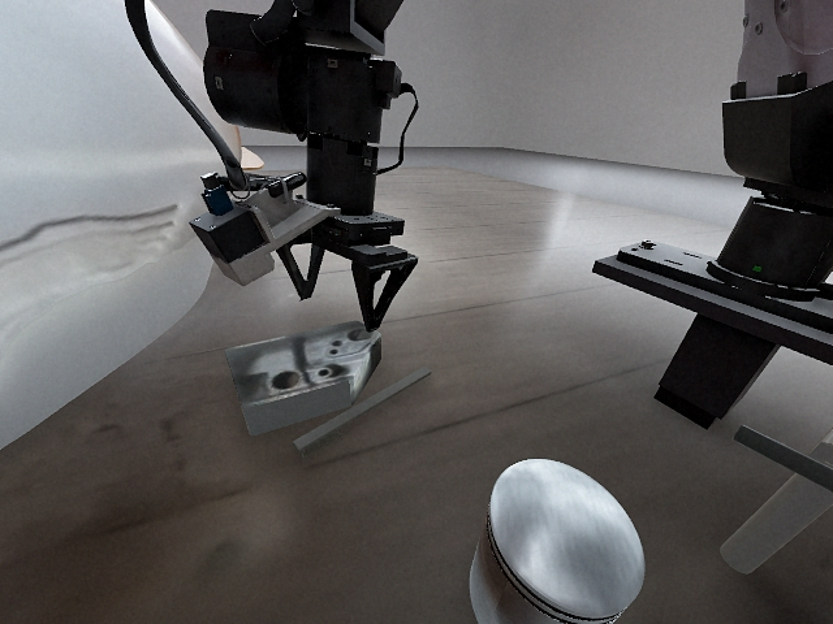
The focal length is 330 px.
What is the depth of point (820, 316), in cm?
22.0
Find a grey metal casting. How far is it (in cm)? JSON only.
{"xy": [266, 382], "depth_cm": 27.4}
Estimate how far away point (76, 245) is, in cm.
20.8
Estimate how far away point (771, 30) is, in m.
0.19
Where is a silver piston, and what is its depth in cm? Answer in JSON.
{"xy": [536, 562], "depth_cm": 13.1}
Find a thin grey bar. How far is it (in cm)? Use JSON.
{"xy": [387, 394], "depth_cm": 29.7}
